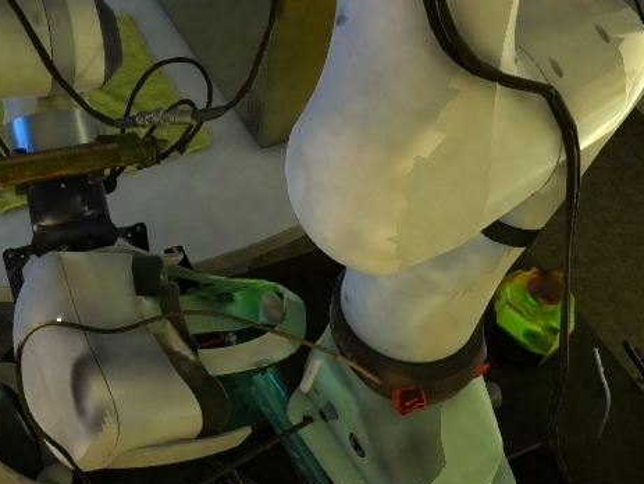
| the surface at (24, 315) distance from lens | 48.0 centimeters |
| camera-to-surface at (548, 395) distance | 73.0 centimeters |
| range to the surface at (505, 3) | 31.0 centimeters |
